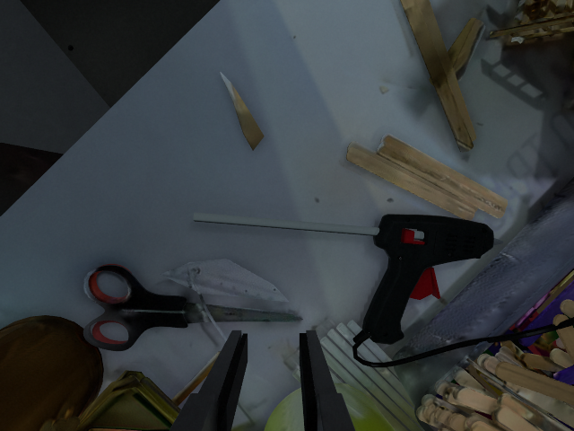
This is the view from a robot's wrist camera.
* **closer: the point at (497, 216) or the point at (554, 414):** The point at (554, 414).
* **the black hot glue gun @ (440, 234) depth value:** 9 inches.
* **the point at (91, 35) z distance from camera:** 21 inches.
